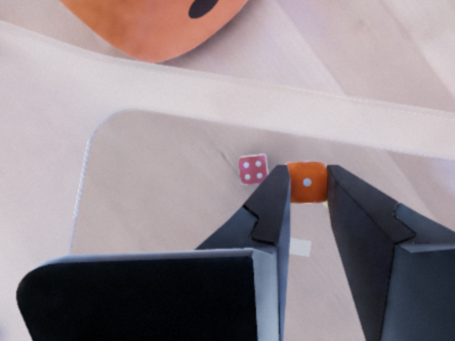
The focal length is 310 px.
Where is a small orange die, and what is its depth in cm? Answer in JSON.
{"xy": [313, 183], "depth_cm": 10.4}
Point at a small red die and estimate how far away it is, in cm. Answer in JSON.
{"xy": [247, 171], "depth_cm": 15.4}
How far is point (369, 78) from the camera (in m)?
0.173
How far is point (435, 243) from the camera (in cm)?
5.9
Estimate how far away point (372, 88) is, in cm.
17.3
